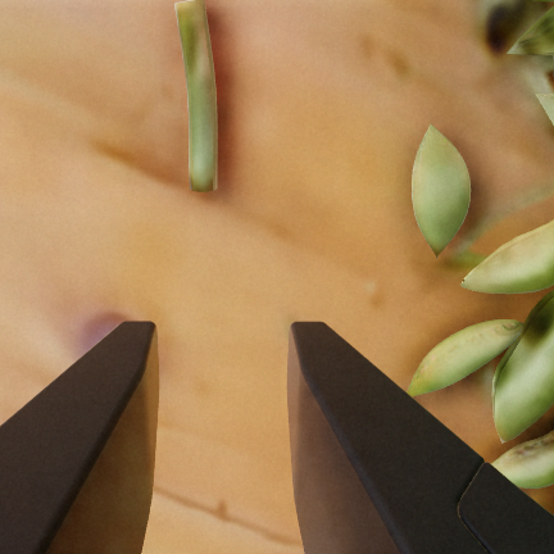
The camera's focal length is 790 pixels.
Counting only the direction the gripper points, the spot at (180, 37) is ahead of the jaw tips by 63 mm.
